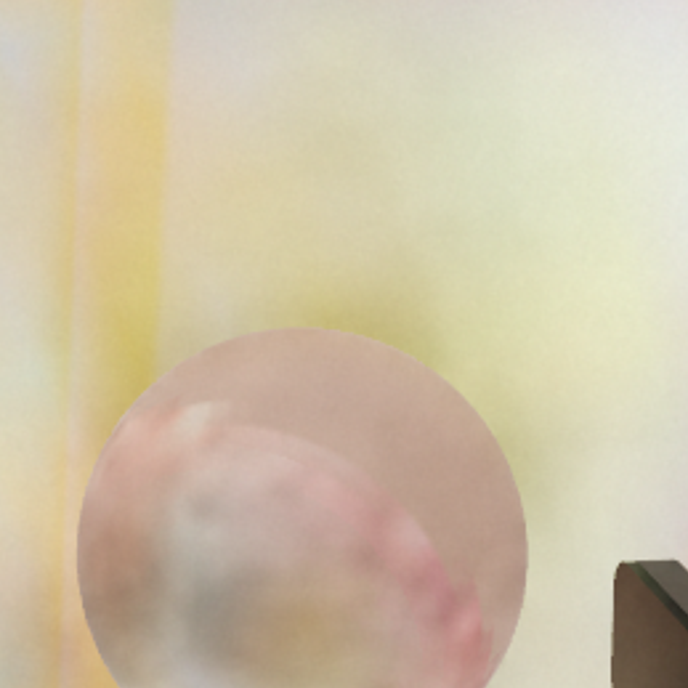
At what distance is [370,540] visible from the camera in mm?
126

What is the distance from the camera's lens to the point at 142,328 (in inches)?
7.02

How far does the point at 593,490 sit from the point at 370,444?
0.07m

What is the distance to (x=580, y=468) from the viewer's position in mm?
190

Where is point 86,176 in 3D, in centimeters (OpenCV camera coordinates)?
(-4.1, -2.6, 17.3)

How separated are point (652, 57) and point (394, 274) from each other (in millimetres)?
52

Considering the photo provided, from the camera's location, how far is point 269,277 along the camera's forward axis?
7.04 inches

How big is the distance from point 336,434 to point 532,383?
64mm

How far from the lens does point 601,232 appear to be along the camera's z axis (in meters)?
0.18

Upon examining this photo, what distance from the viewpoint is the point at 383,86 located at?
6.90 inches

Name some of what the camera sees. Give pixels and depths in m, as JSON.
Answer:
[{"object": "pink ball", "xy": [357, 620], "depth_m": 0.125}]

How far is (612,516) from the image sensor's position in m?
0.19

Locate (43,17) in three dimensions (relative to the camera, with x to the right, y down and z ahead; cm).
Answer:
(-4.6, -5.0, 16.8)

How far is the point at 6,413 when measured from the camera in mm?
179

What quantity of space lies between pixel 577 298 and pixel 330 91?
5.3cm
